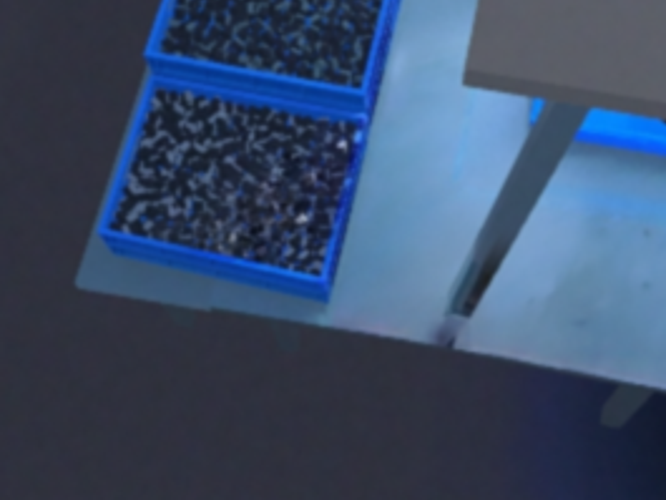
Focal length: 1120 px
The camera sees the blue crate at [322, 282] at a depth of 6 ft.
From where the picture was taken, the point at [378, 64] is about 7 ft away.
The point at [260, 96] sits 6 ft from the camera.
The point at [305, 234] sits 6 ft from the camera.
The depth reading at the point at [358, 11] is 6 ft.
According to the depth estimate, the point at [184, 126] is 7 ft from the camera.
